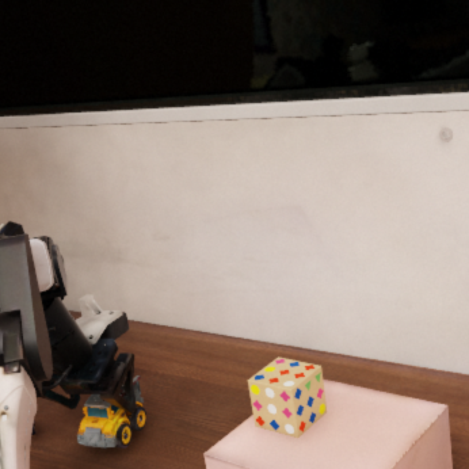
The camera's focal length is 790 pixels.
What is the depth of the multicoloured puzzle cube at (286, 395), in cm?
85.0
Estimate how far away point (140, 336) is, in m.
1.36
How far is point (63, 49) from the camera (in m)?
1.37
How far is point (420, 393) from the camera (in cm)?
104.7
